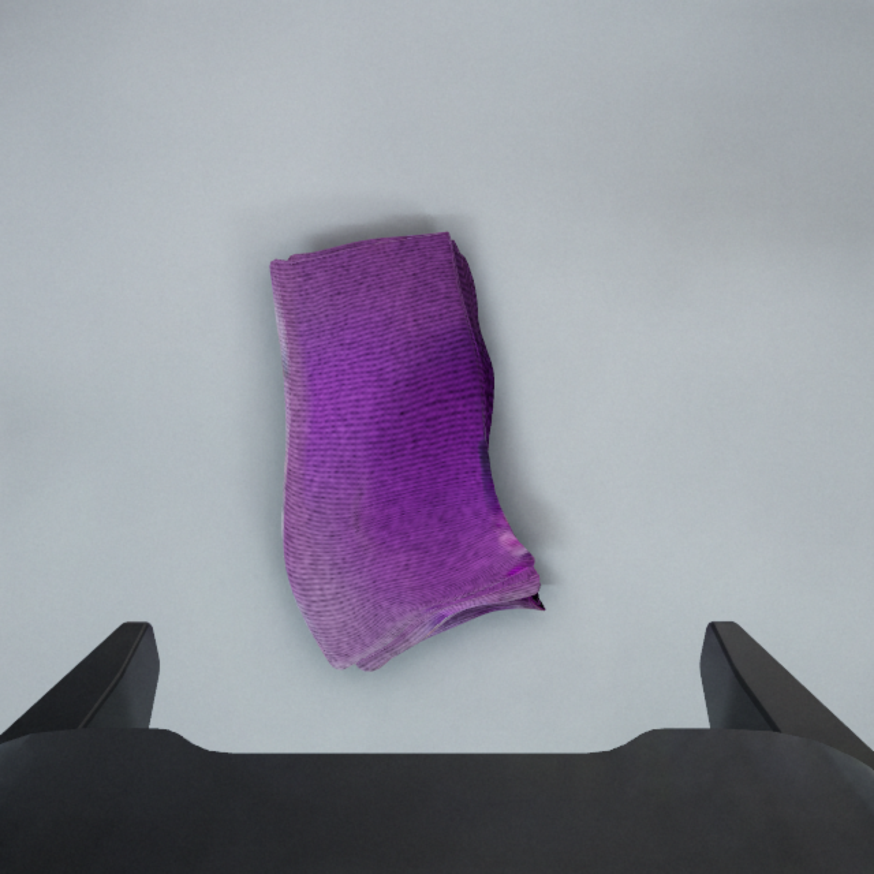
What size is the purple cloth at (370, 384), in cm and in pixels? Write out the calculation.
Physical size ~ 14.2 cm
Endpoints: (340, 246), (426, 639)
Size in pixels = sqrt((426 - 340)**2 + (639 - 246)**2) = 402 px
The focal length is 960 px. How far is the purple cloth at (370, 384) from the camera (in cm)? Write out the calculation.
Distance = focal length * physical size / size in pixels = 960 * 14.2 / 402 = 33.9 cm
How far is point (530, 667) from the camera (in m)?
0.36
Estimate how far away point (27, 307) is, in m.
0.36
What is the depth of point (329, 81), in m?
0.37
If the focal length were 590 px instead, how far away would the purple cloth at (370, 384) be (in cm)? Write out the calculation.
Distance = focal length * physical size / size in pixels = 590 * 14.2 / 402 = 20.8 cm
